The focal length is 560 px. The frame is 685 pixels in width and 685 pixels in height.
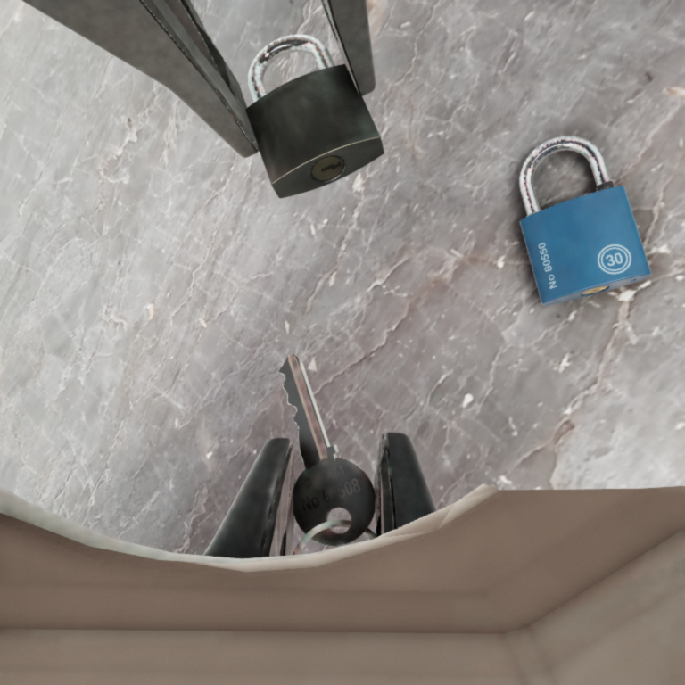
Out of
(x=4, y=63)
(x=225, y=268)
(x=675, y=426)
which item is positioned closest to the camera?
(x=675, y=426)

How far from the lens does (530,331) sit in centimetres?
22.3

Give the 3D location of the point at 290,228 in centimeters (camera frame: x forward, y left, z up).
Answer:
(27.9, 2.6, 5.7)

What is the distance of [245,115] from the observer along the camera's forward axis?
0.156m

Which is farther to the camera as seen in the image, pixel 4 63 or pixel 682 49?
pixel 4 63

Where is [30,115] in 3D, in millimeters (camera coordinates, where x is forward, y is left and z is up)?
(385, 214, 156)

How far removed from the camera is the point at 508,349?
0.226 meters

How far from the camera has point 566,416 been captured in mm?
214

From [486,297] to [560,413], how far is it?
2.14 inches

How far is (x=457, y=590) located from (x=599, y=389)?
0.697 ft

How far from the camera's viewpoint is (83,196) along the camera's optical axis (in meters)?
0.353

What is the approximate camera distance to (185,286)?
308 mm

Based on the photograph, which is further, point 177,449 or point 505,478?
point 177,449

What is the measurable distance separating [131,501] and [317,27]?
272 millimetres

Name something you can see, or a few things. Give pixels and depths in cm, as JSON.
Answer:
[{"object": "key", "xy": [311, 505], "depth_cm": 11.1}, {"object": "black padlock", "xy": [302, 144], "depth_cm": 14.9}, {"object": "blue padlock", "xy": [565, 251], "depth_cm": 20.4}]

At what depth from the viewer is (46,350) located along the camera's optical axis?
0.359m

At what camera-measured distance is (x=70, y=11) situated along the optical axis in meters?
0.103

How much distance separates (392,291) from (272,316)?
0.065 meters
